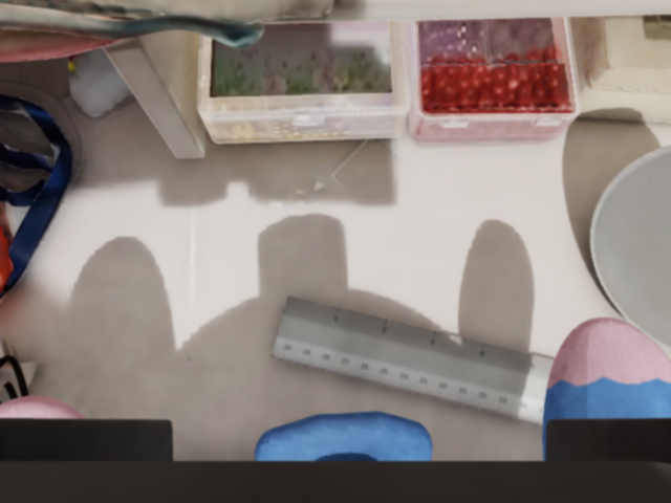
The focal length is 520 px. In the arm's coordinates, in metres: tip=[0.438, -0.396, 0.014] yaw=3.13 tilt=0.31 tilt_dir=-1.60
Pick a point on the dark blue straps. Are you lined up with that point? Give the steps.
Dark blue straps: at (38, 201)
Going straight down, the gripper lands at: (352, 440)
Gap right in the image: about -0.160 m
Gap up in the image: about 0.106 m
Image right, in the arm's axes = (cos(yaw), sin(yaw)) = (cos(3.13), sin(3.13)) = (-1.000, 0.012)
Image up, in the arm's axes = (-sin(yaw), cos(yaw)) = (-0.012, -1.000)
Move = gap right * image right + gap up * image up = -0.160 * (-1.000, 0.012) + 0.106 * (-0.012, -1.000) = (0.159, -0.108) m
Target = tip + move = (0.438, -0.396) + (0.159, -0.108) = (0.597, -0.504) m
Distance to move = sqrt(0.159^2 + (-0.108)^2) = 0.192 m
Lined up (within 0.02 m)? 0.192 >= 0.02, so no
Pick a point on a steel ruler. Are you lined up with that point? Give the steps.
Steel ruler: at (510, 372)
Going straight down, the gripper lands at: (352, 440)
Gap right in the image: about 0.084 m
Gap up in the image: about 0.020 m
Image right, in the arm's axes = (cos(yaw), sin(yaw)) = (cos(3.13), sin(3.13)) = (-1.000, 0.012)
Image up, in the arm's axes = (-sin(yaw), cos(yaw)) = (-0.012, -1.000)
Move = gap right * image right + gap up * image up = 0.084 * (-1.000, 0.012) + 0.020 * (-0.012, -1.000) = (-0.084, -0.019) m
Target = tip + move = (0.438, -0.396) + (-0.084, -0.019) = (0.354, -0.415) m
Distance to move = sqrt((-0.084)^2 + (-0.019)^2) = 0.086 m
Lined up (within 0.02 m)? 0.086 >= 0.02, so no
